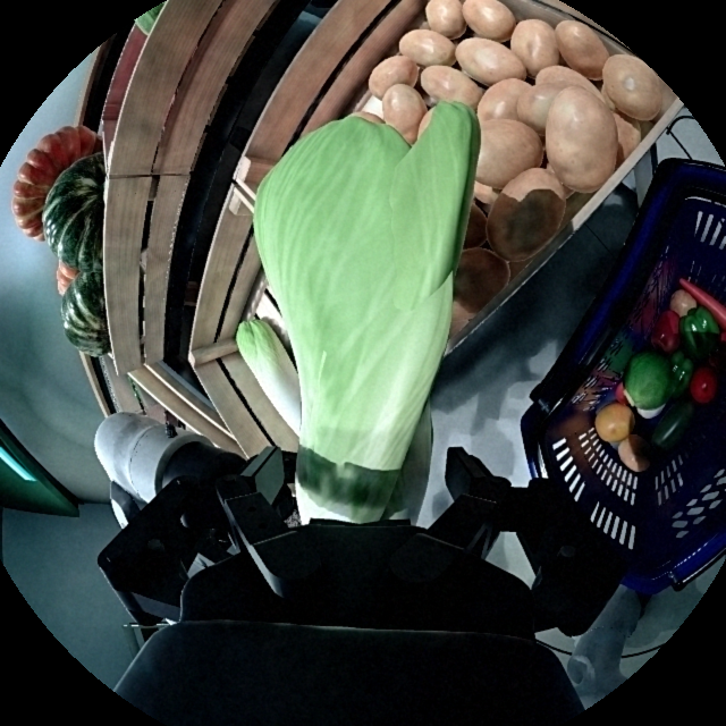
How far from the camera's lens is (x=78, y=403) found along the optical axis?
1.066 m

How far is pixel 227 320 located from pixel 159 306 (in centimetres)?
17.1

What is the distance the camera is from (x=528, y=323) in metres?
0.619

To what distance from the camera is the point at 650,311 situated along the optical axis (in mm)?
269

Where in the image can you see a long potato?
(584, 154)

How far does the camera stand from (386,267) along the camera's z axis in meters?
0.083

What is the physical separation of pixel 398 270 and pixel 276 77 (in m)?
0.924

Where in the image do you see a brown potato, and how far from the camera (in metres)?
(483, 69), 0.173 metres

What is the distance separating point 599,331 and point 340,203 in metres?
0.309

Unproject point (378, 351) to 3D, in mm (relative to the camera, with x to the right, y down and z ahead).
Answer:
(5, -4, 88)

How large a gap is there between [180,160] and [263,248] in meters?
0.321

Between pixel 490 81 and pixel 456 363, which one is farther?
pixel 456 363

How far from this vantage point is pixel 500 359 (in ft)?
2.227

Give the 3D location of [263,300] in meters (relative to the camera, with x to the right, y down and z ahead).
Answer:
(-0.211, -0.134, 0.569)

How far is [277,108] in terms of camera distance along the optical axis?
25.3 cm

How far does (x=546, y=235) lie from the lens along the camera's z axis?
0.168 meters

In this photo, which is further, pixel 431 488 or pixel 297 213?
pixel 431 488

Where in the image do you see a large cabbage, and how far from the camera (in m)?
(376, 195), 0.085 m

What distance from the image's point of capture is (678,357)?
27.3 centimetres

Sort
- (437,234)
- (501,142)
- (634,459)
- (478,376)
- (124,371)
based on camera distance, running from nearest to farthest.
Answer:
(437,234)
(501,142)
(634,459)
(124,371)
(478,376)

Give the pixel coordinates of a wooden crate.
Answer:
(123, 231)
